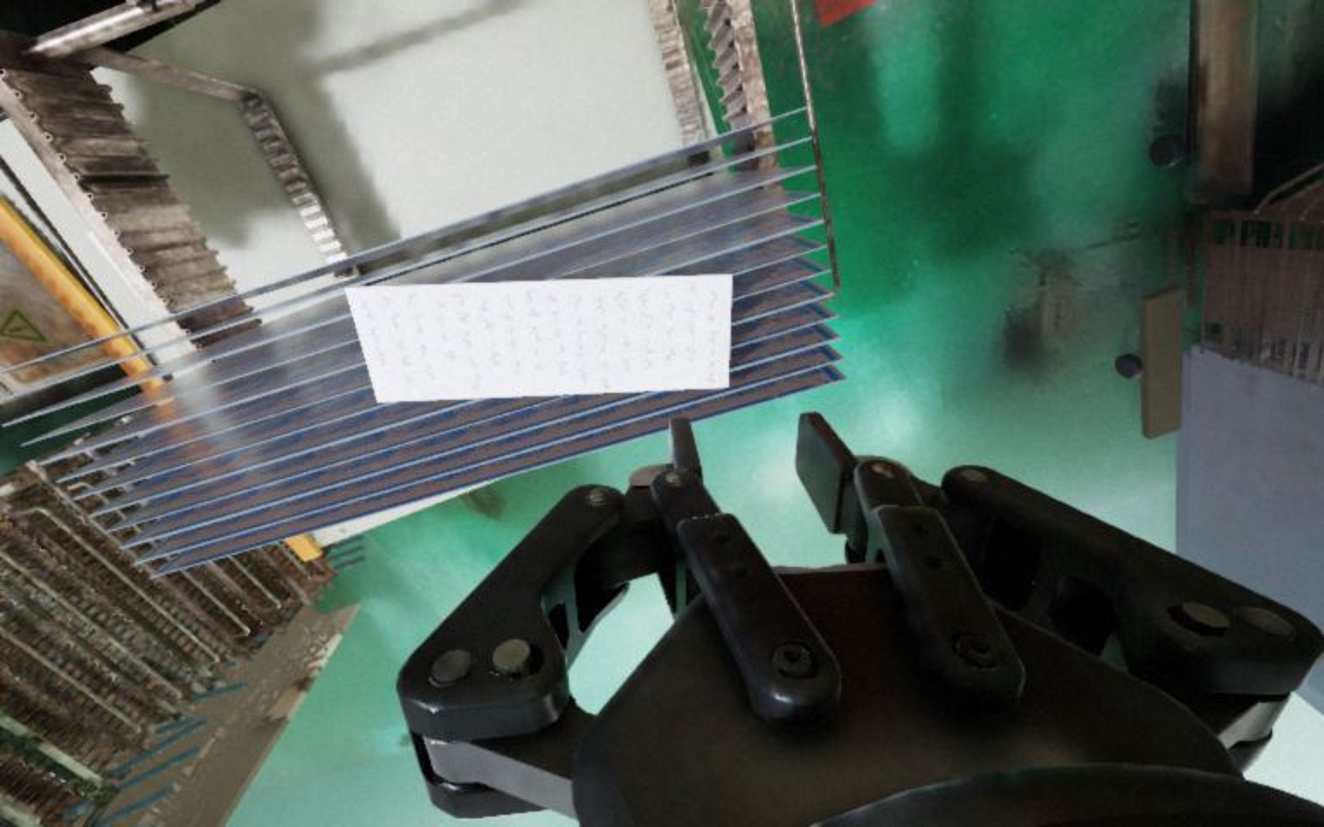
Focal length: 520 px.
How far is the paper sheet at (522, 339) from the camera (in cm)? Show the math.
Physical size ~ 21.4 cm
Opposite edges: (362, 345), (730, 332)
Size in the image = sqrt((730 - 362)**2 + (345 - 332)**2) = 368 px
Depth = focal length * physical size / size in the image = 520 * 21.4 / 368 = 30.2 cm
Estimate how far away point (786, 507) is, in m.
1.82
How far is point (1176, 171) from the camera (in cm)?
141.2
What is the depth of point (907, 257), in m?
1.48
